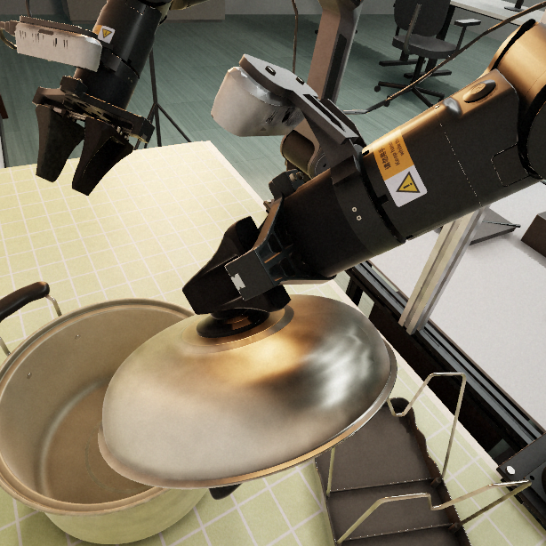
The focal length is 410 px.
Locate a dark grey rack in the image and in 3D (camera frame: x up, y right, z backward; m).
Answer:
[386, 487], at (-0.243, 0.128, -0.458)

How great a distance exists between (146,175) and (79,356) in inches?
21.12

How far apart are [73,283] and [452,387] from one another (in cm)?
75.6

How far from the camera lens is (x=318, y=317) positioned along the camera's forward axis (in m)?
0.279

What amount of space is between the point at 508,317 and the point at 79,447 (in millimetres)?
687

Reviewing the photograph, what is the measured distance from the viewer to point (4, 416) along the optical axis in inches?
14.68

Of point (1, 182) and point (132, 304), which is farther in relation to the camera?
point (1, 182)

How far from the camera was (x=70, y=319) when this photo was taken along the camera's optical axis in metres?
0.441

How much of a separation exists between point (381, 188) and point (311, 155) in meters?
0.520

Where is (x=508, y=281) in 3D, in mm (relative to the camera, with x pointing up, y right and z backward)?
(-16, 452, -782)

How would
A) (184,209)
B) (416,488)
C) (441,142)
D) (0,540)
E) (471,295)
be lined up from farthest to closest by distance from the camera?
1. (184,209)
2. (471,295)
3. (416,488)
4. (0,540)
5. (441,142)

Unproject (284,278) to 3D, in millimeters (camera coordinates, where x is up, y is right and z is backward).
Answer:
(-3, 5, -197)

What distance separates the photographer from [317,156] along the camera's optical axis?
68.8 cm

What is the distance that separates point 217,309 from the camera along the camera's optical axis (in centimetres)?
26.0

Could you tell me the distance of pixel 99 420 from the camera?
1.589 ft

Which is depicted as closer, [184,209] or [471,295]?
[471,295]

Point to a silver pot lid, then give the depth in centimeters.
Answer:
[203,367], 24.0 centimeters

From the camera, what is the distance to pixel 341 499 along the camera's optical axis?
0.444 metres

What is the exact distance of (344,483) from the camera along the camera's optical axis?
457mm
